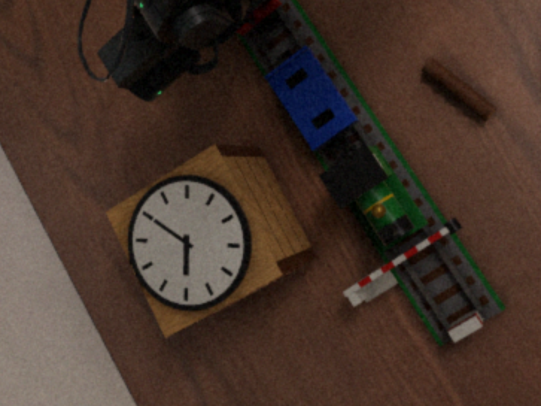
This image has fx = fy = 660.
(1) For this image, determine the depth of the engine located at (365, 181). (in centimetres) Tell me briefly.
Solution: That's 62.6 cm.
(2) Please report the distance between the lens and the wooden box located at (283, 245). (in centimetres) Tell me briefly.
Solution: 67.1 cm, roughly.
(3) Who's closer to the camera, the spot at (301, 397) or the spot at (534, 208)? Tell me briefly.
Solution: That's the spot at (534, 208).
